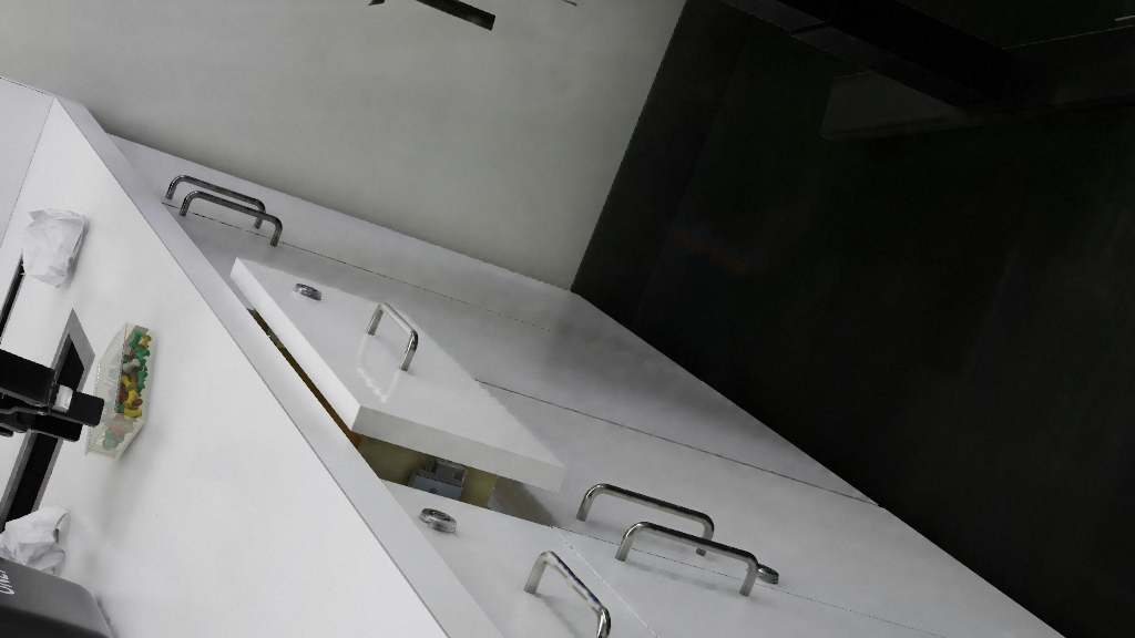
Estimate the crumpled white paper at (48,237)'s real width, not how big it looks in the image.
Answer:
0.06 m
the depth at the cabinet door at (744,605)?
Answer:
1.32 m
